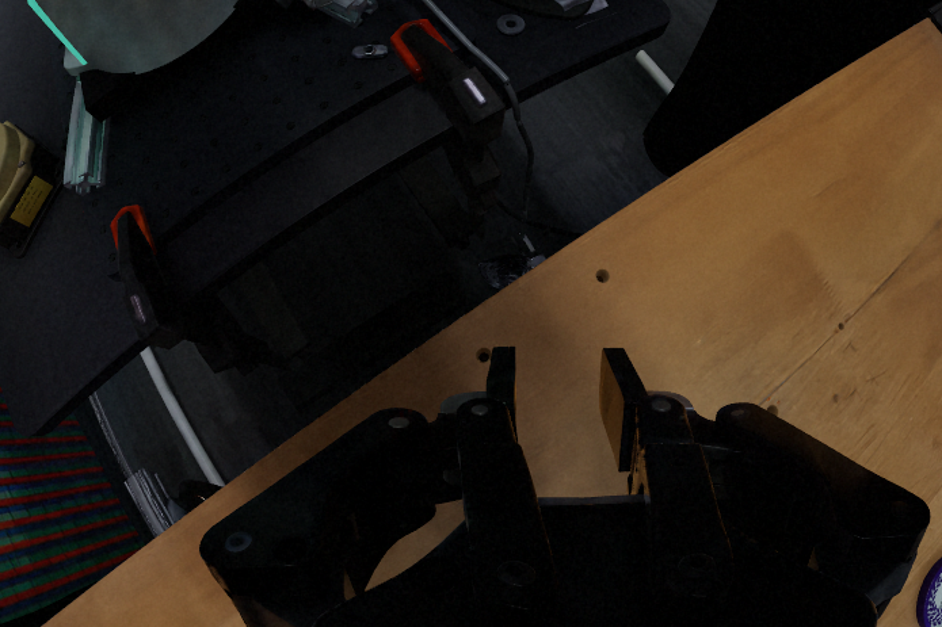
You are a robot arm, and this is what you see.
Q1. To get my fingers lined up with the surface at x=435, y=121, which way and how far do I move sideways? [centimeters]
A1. Maybe 6.6 centimetres to the left.

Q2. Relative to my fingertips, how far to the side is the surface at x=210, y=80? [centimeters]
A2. For the surface at x=210, y=80: 23.1 centimetres to the left.

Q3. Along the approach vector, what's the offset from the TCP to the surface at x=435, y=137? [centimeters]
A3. 19.5 centimetres along the approach axis.

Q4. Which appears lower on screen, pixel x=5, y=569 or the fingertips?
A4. In the picture, pixel x=5, y=569 appears lower than the fingertips.

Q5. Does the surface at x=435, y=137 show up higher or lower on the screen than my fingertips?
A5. In the photo, the surface at x=435, y=137 appears higher than the fingertips.

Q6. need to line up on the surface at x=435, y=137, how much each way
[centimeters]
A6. Move 6.5 centimetres to the left and 7.6 centimetres up to align with the surface at x=435, y=137.

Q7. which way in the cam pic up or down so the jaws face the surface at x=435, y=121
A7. Up, as the camera sees it.

